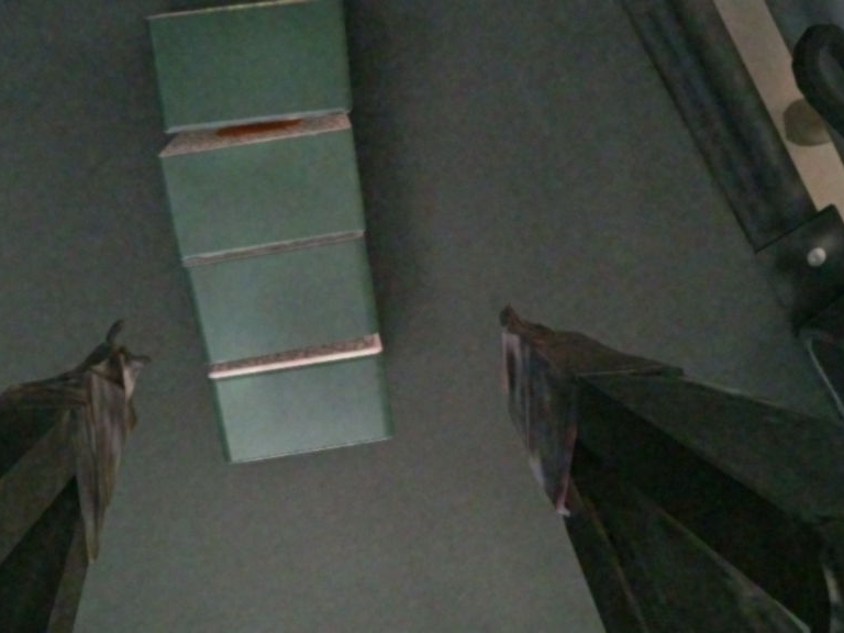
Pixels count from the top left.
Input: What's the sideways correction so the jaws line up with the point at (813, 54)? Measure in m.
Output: right by 0.12 m
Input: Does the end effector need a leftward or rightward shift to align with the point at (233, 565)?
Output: left
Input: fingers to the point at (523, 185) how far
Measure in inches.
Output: 4 in
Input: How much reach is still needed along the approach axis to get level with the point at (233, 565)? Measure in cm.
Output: 5 cm
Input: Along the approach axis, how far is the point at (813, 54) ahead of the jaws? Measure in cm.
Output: 10 cm
